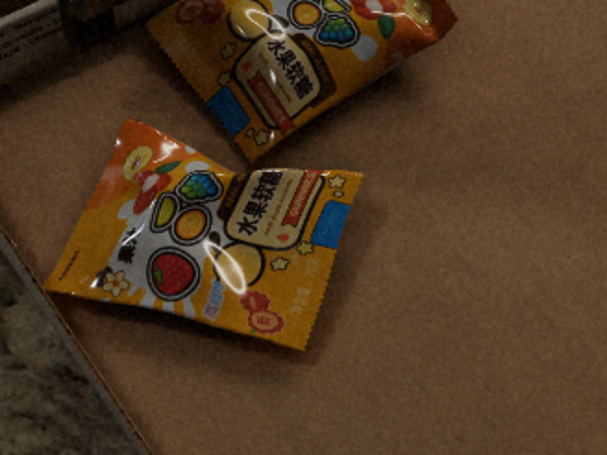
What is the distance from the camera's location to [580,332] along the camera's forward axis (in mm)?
1491

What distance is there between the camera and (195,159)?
153.1 cm

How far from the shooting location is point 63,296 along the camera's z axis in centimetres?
151.3

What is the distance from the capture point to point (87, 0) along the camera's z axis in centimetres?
147.3

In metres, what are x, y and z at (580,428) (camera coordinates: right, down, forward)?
(0.109, 0.079, 1.465)

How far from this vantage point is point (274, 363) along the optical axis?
1.49 meters

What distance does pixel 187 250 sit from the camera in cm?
150.0

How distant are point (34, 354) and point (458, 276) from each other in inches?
6.89

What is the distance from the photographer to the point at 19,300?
1.52 meters

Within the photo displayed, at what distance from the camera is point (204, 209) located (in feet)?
4.95

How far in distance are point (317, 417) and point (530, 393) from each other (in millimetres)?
85

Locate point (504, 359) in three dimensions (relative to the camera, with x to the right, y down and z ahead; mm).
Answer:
(80, 53, 1485)

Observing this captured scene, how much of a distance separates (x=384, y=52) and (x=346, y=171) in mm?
66

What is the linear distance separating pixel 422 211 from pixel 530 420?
4.39 inches

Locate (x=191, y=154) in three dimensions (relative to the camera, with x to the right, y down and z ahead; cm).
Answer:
(-4.6, -3.0, 153.6)

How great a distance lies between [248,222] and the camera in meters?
1.51
